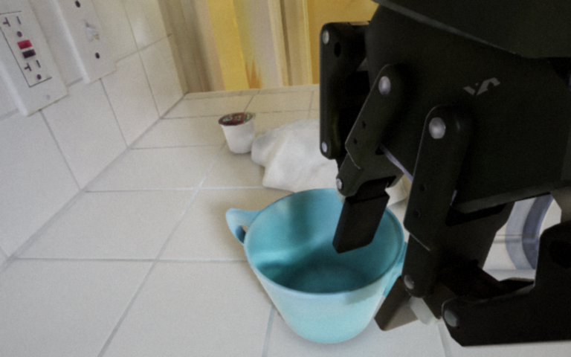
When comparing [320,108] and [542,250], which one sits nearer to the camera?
[542,250]

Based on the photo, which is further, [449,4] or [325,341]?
[325,341]

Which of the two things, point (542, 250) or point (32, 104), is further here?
point (32, 104)

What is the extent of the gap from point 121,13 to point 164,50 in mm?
125

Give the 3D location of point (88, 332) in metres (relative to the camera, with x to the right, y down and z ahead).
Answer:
(-0.143, 0.111, 0.257)

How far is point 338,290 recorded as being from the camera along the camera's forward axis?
0.835 ft

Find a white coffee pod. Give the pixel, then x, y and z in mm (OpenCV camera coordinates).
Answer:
(245, 132), at (-51, -58, 452)

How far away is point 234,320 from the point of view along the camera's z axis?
250mm

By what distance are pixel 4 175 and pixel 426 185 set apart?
382 mm

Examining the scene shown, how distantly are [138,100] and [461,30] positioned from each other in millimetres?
561

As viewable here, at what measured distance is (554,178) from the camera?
74mm

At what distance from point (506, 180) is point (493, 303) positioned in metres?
0.033

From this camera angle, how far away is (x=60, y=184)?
397mm

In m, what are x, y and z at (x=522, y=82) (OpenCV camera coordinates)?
(0.051, -0.021, 0.076)

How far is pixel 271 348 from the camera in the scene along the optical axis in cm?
22.9

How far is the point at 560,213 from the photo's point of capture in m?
0.228

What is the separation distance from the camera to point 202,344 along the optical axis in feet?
0.778

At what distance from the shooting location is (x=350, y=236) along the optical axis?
0.176m
